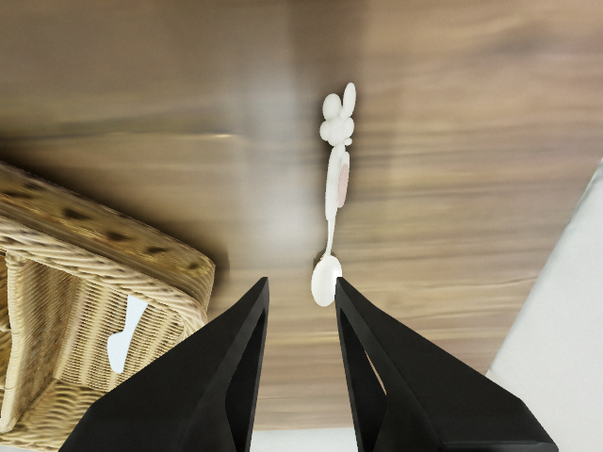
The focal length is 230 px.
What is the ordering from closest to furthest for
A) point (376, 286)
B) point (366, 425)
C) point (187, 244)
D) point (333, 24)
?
point (366, 425) < point (333, 24) < point (187, 244) < point (376, 286)

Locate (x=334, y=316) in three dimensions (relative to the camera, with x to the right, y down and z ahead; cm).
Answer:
(3.8, 10.2, 25.3)

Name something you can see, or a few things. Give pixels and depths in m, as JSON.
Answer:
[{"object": "light blue knife", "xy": [114, 342], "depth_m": 0.253}, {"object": "rabbit-handled spoon", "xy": [324, 290], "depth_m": 0.224}]

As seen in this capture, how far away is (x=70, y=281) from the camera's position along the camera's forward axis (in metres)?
0.203

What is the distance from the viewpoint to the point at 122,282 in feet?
0.467

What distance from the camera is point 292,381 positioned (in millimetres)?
310

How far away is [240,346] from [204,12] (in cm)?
18.2

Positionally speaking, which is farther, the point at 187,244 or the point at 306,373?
the point at 306,373

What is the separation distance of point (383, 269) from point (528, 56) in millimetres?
184

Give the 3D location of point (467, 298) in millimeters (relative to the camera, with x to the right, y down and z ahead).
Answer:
(179, 79, 243)

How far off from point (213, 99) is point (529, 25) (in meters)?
0.206

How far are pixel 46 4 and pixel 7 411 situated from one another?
1.141ft

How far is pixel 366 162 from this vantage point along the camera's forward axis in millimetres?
177

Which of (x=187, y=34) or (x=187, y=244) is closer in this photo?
(x=187, y=34)

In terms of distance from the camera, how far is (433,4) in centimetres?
13.5

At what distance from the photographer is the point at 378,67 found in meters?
0.149

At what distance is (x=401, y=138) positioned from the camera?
16.9 cm

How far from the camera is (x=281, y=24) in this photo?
139 millimetres
